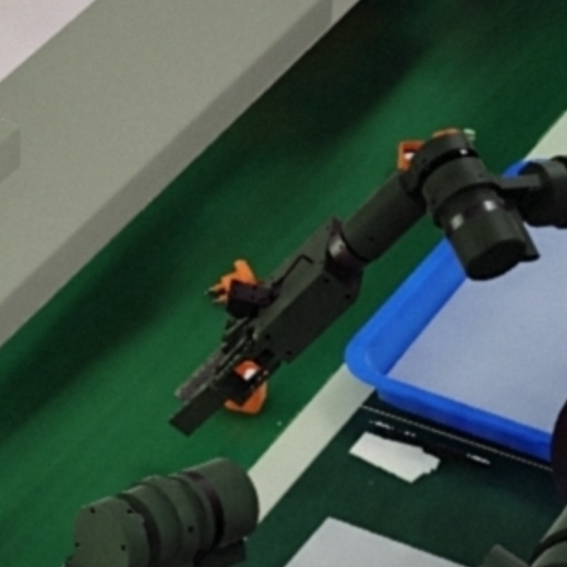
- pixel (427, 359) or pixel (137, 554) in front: Pixel (137, 554).
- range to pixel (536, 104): 3.7 m.
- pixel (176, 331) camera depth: 3.3 m.
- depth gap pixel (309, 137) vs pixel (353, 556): 0.6 m.
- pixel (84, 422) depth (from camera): 3.1 m.
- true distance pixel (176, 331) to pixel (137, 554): 1.1 m.
